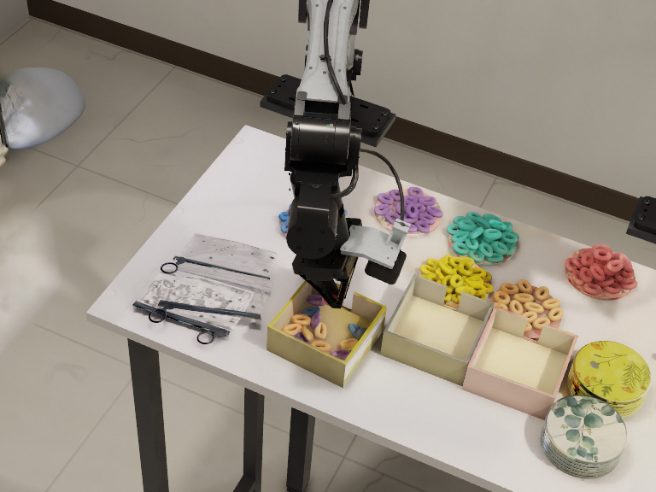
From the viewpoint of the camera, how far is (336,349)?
143.8 cm

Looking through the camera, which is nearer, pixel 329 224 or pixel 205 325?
pixel 329 224

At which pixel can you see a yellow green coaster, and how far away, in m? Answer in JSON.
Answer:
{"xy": [616, 368], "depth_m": 1.411}

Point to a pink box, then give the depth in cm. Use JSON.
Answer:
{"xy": [517, 361], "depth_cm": 144.4}

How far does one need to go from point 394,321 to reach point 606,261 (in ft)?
1.142

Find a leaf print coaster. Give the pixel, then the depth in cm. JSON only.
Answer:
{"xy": [576, 416], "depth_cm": 135.3}

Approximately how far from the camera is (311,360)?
4.613 feet

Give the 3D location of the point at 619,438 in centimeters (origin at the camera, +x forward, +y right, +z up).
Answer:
(133.4, 35.8, -23.6)

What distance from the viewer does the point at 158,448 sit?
67.60 inches

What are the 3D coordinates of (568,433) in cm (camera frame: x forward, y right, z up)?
(133.4, 29.5, -23.0)

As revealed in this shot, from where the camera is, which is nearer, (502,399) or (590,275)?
(502,399)

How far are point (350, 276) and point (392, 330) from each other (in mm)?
134

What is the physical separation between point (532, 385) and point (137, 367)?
564mm

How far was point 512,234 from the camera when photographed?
5.240 ft

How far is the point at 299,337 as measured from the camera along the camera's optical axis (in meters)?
1.438

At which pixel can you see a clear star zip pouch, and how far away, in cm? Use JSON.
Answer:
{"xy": [207, 250], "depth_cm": 152.9}

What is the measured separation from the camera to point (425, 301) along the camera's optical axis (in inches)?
59.38

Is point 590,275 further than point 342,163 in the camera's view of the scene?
Yes

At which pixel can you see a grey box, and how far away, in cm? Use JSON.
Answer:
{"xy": [454, 335], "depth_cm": 146.9}

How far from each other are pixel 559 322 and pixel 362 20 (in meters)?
0.493

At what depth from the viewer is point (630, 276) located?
1567 mm

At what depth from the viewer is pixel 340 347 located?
143.4 centimetres
